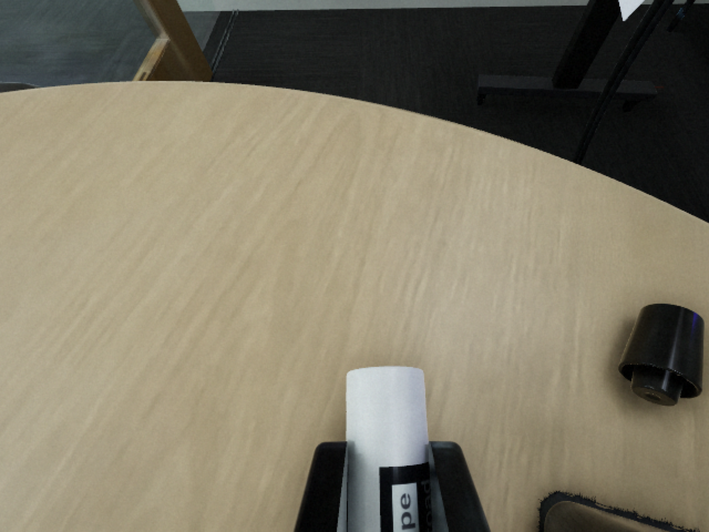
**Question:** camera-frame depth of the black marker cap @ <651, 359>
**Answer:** Approx. 7.8 centimeters

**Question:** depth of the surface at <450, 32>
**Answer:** Approx. 134.9 centimeters

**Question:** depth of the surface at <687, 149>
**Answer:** Approx. 94.4 centimeters

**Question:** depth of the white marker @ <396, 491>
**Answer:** Approx. 5.5 centimeters

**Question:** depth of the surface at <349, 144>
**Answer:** Approx. 14.6 centimeters

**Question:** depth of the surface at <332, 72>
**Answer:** Approx. 127.4 centimeters

